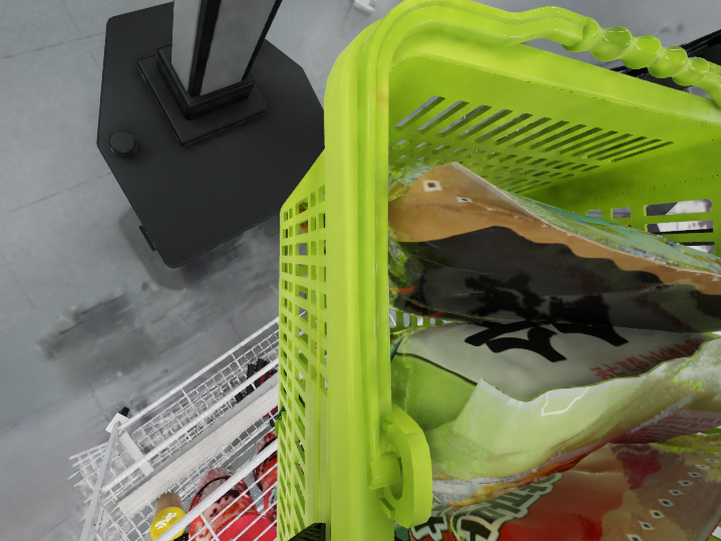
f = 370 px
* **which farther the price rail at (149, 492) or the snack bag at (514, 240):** the price rail
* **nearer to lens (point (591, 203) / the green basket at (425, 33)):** the green basket at (425, 33)
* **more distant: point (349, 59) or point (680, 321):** point (680, 321)
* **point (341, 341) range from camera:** 10.5 centimetres
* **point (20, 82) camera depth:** 83.9 centimetres
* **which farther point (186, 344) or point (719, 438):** point (186, 344)
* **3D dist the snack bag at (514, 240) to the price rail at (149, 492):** 89.8 centimetres
